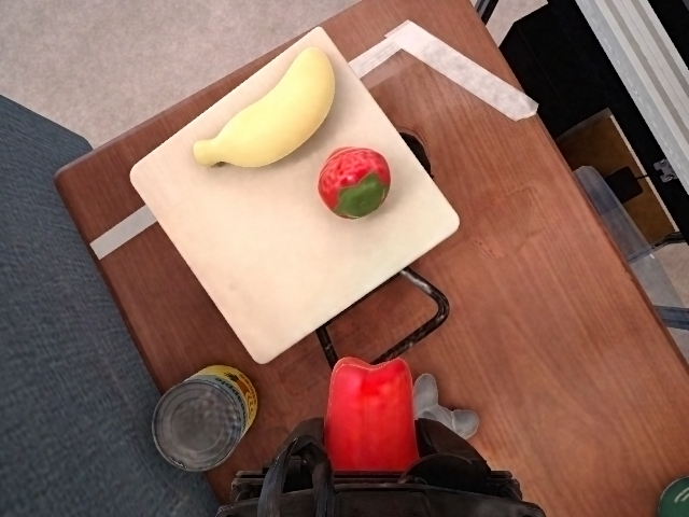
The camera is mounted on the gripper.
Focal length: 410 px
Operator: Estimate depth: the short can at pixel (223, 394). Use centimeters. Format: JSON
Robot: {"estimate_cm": 29.5}
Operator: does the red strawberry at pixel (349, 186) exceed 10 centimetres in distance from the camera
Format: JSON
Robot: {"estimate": true}
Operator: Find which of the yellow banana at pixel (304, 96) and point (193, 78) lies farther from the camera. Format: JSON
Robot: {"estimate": "point (193, 78)"}
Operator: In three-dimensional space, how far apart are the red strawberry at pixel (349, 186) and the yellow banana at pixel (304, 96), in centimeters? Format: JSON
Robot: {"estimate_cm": 5.6}
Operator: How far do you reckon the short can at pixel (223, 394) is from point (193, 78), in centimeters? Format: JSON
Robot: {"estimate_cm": 97.6}
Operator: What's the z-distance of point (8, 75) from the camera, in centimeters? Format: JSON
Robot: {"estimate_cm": 105.7}
